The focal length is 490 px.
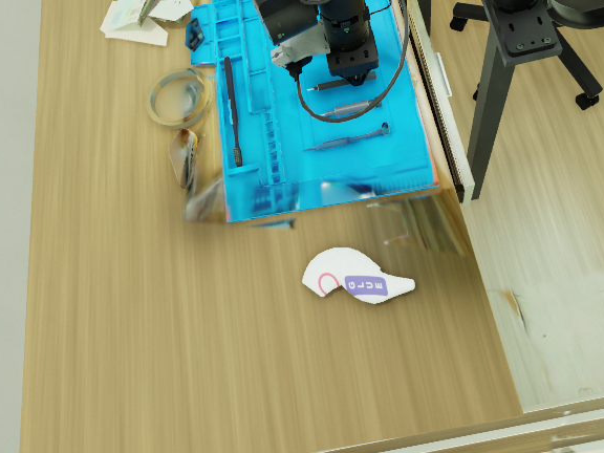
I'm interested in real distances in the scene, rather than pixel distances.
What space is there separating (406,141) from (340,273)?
0.717ft

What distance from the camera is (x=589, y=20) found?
1044 mm

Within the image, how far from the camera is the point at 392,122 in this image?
70.2 cm

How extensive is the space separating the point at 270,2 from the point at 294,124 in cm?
22.8

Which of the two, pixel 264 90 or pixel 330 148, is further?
pixel 264 90

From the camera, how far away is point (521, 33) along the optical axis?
0.678 m

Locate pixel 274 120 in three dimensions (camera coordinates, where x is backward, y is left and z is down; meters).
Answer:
(-0.745, 0.042, -0.163)

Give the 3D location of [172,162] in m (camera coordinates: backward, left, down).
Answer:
(-0.742, 0.193, -0.097)

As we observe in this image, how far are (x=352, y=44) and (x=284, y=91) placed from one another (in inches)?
6.79

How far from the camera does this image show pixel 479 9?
148.5cm

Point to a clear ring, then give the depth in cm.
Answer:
(176, 106), 80.1 cm

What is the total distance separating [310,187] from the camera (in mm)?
696

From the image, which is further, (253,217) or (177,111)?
(177,111)

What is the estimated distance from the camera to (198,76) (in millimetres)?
797

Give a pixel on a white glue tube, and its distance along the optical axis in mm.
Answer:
(322, 275), 631 mm

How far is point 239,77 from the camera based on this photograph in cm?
79.1

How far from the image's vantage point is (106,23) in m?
0.900

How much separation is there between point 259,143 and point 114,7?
0.417m

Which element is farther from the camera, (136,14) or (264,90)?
(136,14)
